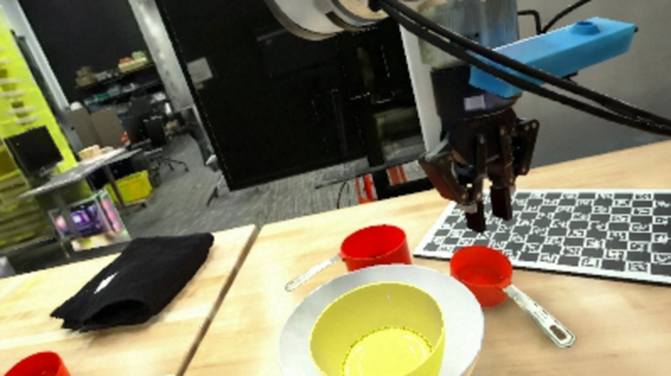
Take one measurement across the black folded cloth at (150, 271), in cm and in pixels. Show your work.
Actual span ≈ 24.9 cm
Edges: (81, 333), (194, 232)
Span in pixels = √((194 − 81)² + (333 − 232)²) = 152 px
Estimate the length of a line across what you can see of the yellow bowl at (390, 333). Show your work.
Actual span ≈ 11.8 cm
Edges: (308, 345), (445, 345)
Span in pixels = 445 − 308 = 137 px
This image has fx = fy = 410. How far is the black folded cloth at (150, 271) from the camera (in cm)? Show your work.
Depth = focal length × actual span / span in pixels = 410 × 24.9 / 152 = 67.2 cm
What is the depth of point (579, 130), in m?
0.823
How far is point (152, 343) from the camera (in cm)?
56.3
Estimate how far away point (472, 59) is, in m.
0.220
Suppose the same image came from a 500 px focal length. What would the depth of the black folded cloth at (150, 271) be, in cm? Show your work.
Depth = focal length × actual span / span in pixels = 500 × 24.9 / 152 = 81.9 cm
